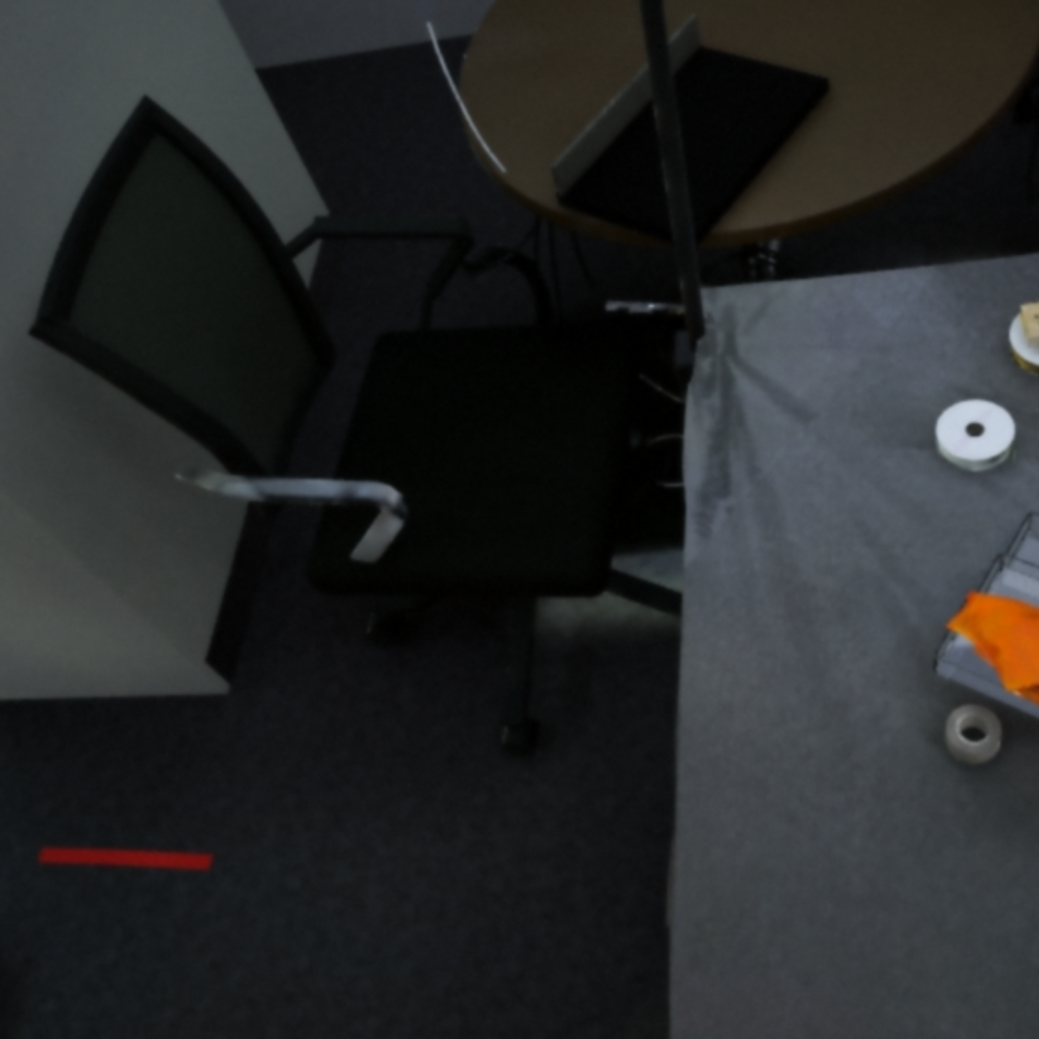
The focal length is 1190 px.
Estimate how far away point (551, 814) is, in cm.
197.0
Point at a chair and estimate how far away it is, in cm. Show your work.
Position in the image: (538, 474)
Endpoints: (105, 155), (661, 611)
Span in the image = sqrt((661 - 105)^2 + (611 - 155)^2) = 719 px
True span: about 110.4 cm
Depth = focal length * true span / span in the image = 1190 * 110.4 / 719 = 182.7 cm
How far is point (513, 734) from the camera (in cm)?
200.0
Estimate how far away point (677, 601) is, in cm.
202.8
